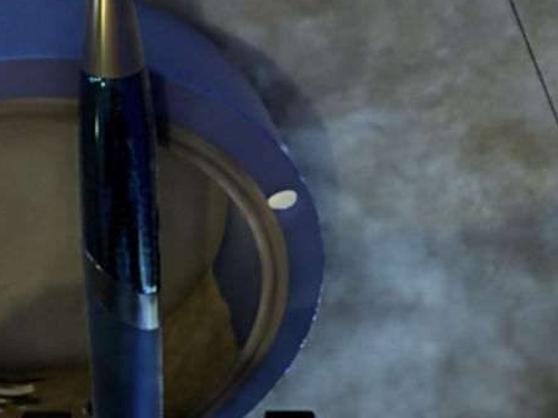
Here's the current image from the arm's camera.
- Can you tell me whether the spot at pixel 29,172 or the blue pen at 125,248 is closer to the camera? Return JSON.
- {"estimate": "blue pen at 125,248"}
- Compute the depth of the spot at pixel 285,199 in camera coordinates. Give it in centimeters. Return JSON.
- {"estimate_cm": 13.8}
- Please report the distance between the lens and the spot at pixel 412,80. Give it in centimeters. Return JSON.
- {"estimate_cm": 16.4}
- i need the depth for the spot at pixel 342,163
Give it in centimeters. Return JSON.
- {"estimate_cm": 17.1}
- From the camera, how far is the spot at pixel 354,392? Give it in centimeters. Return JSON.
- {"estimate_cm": 21.4}
